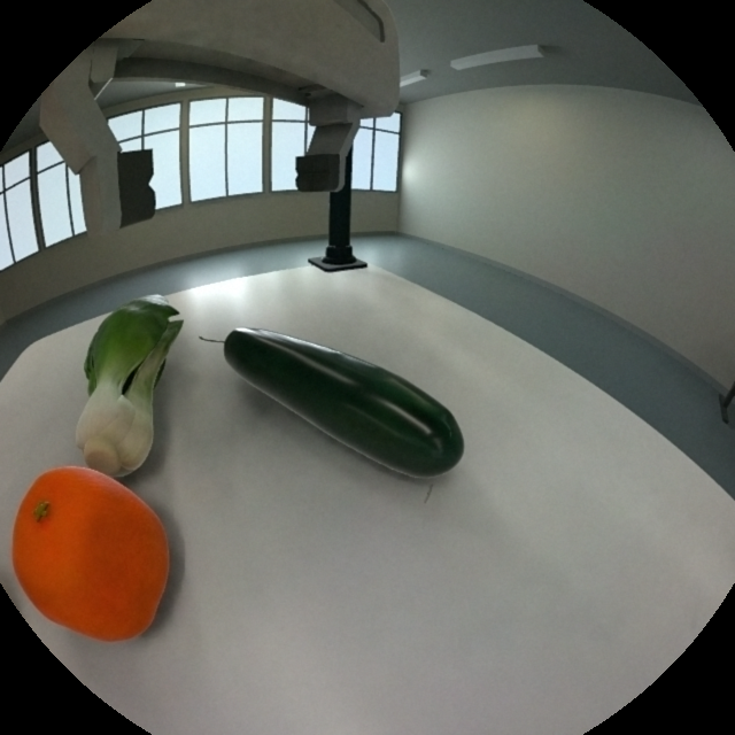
<question>how far the orange fruit near [108, 533] from the spot at [139, 349]
a) 7.2 cm b) 12.3 cm</question>
<answer>b) 12.3 cm</answer>
<question>Relative to the camera, is the spot at [139, 349] farther off than the orange fruit near [108, 533]?
a) Yes b) No</question>
<answer>a) Yes</answer>
<question>Which is closer: the spot at [340, 239], the green cucumber near [318, 386]?
a) the green cucumber near [318, 386] b) the spot at [340, 239]</question>
<answer>a) the green cucumber near [318, 386]</answer>
<question>Distance between the green cucumber near [318, 386] and the spot at [388, 585] please
a) 20.2 cm b) 43.5 cm c) 4.3 cm d) 9.4 cm</question>
<answer>d) 9.4 cm</answer>
<question>From this vantage point, how far off is the spot at [364, 561]?
a) 10.0 cm b) 5.9 cm</question>
<answer>a) 10.0 cm</answer>
<question>Compute the norm of the vector from the spot at [132, 306] to the spot at [364, 561].
a) 21.9 cm b) 15.6 cm</question>
<answer>a) 21.9 cm</answer>
<question>What depth would a depth sensor at the camera report for the spot at [613, 573]?
a) 31.2 cm b) 62.2 cm c) 7.9 cm d) 15.7 cm</question>
<answer>c) 7.9 cm</answer>
<question>the depth at the spot at [132, 306]?
a) 16.3 cm b) 48.9 cm c) 23.5 cm d) 33.9 cm</question>
<answer>a) 16.3 cm</answer>
